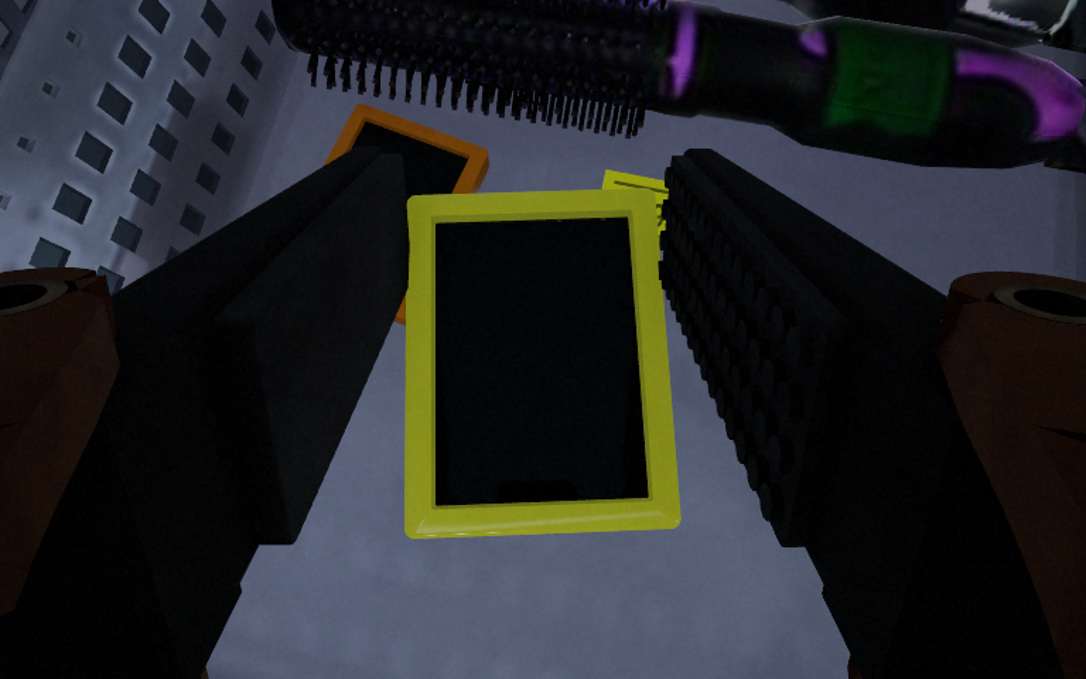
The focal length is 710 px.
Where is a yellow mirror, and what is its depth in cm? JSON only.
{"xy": [560, 286], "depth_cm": 11.1}
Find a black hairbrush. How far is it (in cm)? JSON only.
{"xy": [603, 61], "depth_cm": 18.2}
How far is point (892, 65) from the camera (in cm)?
17.5
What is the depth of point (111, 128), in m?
0.15
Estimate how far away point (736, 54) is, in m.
0.18
